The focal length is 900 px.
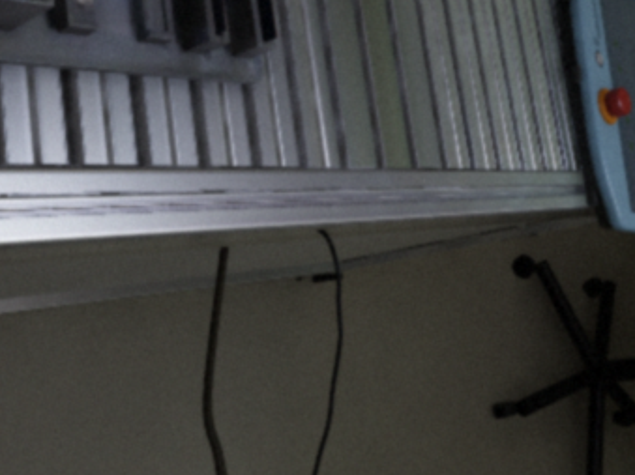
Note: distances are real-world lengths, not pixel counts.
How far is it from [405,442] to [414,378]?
5.05 inches

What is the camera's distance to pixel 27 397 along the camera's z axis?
1310mm

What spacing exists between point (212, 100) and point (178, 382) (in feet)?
3.284

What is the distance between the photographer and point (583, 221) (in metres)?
1.253

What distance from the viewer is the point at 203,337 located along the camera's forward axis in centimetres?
153.0

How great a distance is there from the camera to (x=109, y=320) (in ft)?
4.637

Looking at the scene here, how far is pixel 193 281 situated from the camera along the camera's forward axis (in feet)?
4.404

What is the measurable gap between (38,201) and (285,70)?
0.624 feet

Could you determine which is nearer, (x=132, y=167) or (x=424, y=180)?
(x=132, y=167)

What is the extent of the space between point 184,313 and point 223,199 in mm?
978

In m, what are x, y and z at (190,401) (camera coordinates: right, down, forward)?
(-0.193, 0.251, 1.495)

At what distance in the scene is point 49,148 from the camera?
1.521 ft

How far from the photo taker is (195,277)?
1.346m

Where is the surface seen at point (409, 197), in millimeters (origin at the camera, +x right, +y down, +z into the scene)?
(70, -31, 686)

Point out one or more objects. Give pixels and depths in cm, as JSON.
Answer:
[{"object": "teach pendant", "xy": [624, 174], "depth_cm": 87.1}]

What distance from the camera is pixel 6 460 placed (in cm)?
128.0
